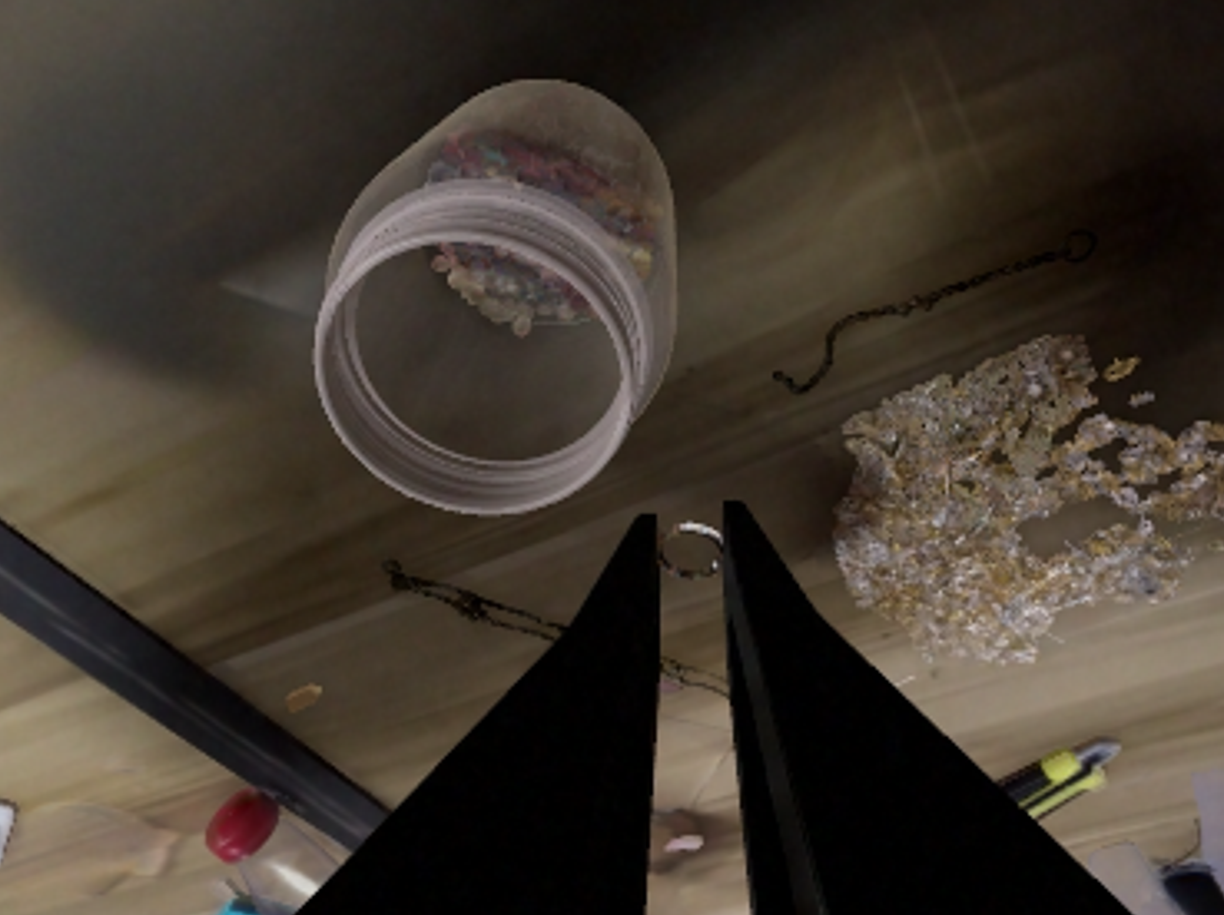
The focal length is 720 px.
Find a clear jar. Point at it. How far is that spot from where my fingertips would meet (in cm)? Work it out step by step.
Where the fingertips would meet: pixel (690, 539), depth ~ 11.3 cm
Clear jar: pixel (512, 422), depth ~ 20.1 cm
Ahead = object depth - fingertip depth = 20.1 - 11.3 = 8.8 cm
Right of the fingertips ~ -4.9 cm
Down from the fingertips ~ -1.1 cm
Straight-line distance = sqrt(ahead**2 + right**2 + down**2) = sqrt(8.8**2 + (-4.9)**2 + (-1.1)**2) = 10.1 cm
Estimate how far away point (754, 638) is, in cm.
7.0
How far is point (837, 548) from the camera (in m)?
0.317
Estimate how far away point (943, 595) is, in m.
0.331
